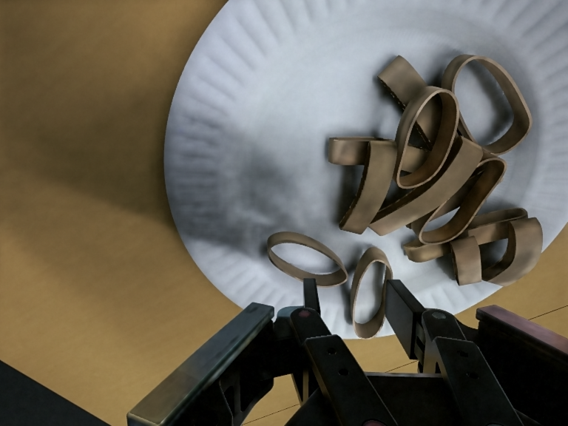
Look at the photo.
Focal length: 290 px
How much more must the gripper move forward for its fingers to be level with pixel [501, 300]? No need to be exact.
It's 6 cm.
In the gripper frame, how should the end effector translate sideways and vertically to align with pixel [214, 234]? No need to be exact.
Move the gripper 8 cm left and 3 cm up.
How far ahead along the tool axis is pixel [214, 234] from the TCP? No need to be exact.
Approx. 1 cm.
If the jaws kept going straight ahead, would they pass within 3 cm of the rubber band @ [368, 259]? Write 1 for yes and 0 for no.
1
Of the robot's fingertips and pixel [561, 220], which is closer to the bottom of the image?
The robot's fingertips are closer to the bottom edge than pixel [561, 220].
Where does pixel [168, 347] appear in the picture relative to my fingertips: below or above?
Pixel [168, 347] appears below the fingertips in the picture.
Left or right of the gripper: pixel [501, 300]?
Easy: right.
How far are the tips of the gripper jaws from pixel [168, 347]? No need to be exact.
The fingertips are 16 cm from pixel [168, 347].
